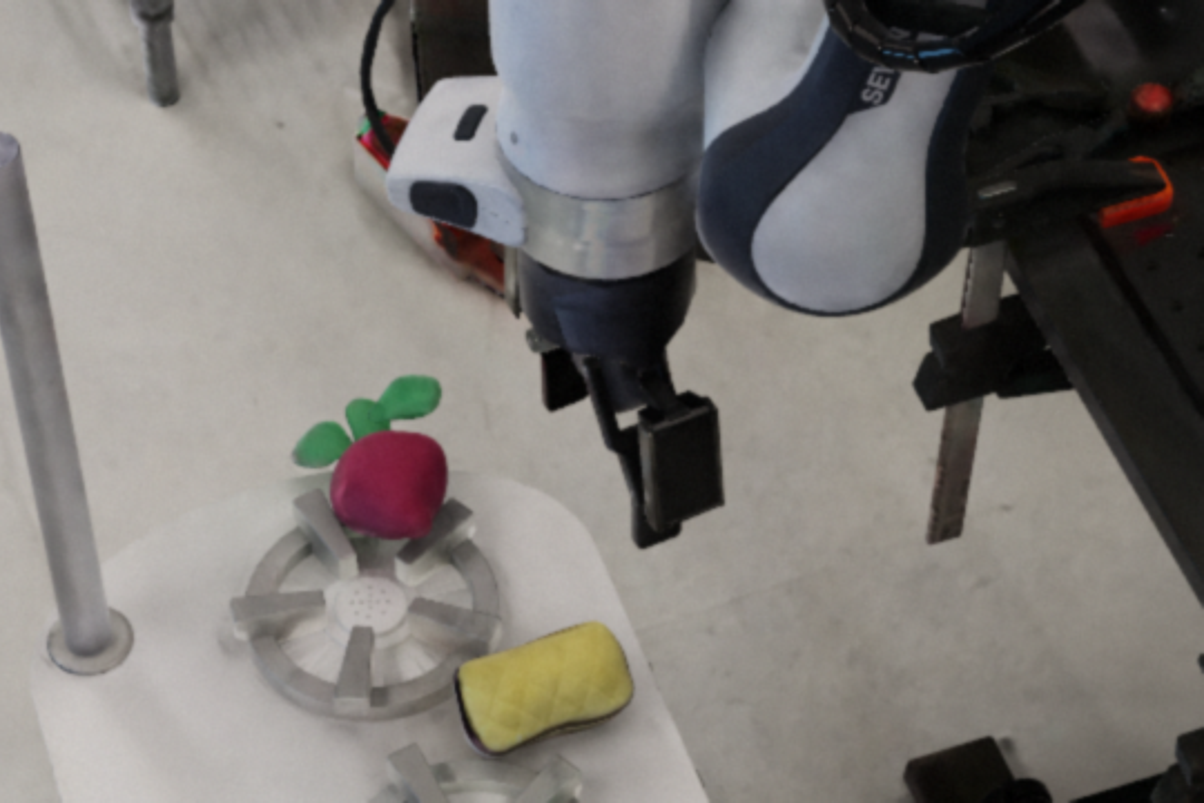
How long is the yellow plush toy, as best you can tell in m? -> 0.09 metres.
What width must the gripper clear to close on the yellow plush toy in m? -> I'd say 0.05 metres.
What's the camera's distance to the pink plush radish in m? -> Somewhere near 1.72 metres.
